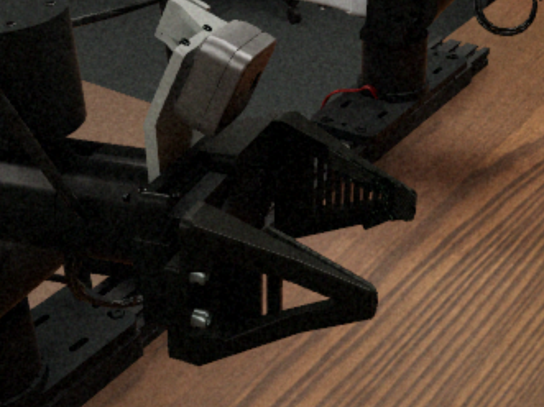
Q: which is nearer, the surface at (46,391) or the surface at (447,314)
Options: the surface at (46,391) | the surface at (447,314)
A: the surface at (46,391)
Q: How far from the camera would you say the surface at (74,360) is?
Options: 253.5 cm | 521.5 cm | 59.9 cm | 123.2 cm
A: 59.9 cm
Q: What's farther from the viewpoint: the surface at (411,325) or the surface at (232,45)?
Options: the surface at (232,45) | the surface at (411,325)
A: the surface at (411,325)
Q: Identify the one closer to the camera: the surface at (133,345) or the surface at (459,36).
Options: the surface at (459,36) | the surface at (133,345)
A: the surface at (133,345)
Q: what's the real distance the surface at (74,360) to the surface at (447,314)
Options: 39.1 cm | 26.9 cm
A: 26.9 cm
